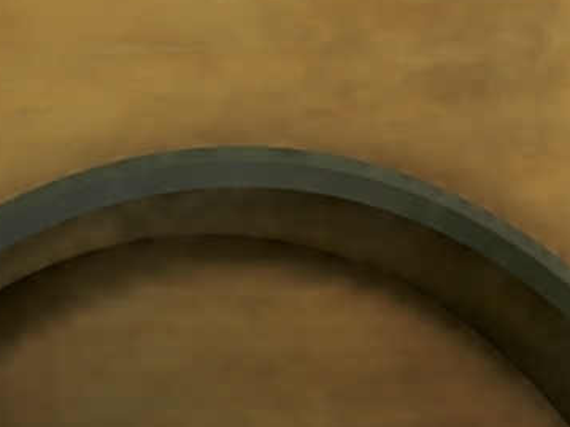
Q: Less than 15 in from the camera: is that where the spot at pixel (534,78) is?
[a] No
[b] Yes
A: b
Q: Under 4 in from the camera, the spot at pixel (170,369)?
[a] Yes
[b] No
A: b
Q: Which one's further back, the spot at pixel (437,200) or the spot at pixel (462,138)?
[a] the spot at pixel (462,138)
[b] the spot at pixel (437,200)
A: a
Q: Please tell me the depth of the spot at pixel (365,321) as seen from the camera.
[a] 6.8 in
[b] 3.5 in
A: a
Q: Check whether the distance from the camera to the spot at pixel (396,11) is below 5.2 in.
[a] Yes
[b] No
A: b
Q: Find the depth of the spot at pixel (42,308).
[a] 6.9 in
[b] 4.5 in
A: a
